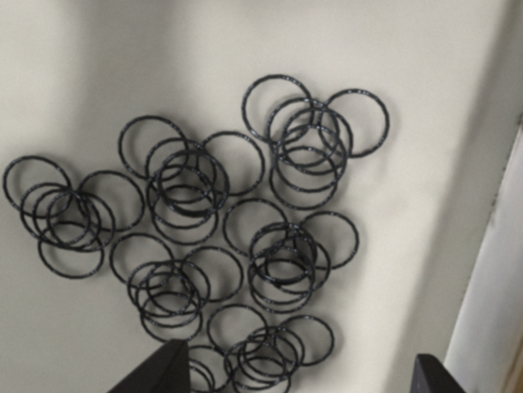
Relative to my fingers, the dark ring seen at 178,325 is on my left.
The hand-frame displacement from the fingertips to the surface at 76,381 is 8 cm left, 7 cm down and 7 cm forward.
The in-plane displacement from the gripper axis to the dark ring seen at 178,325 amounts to 4 cm left and 4 cm down.
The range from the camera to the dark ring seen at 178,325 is 19 cm.
